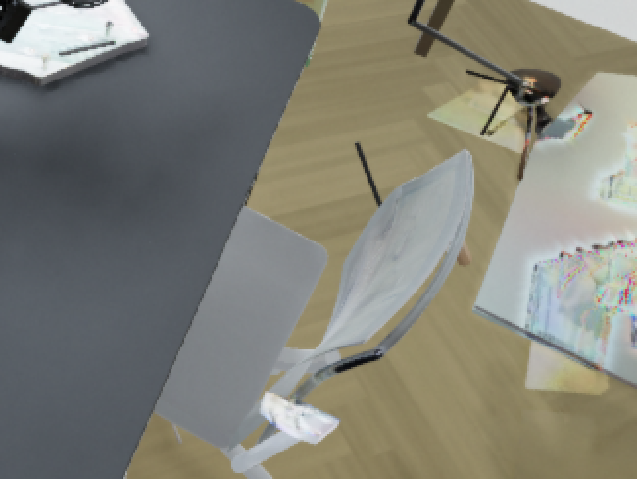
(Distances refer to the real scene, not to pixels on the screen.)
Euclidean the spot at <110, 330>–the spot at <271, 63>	2.0 feet
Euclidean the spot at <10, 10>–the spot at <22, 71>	0.9 feet
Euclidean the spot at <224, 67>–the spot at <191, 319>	1.7 feet
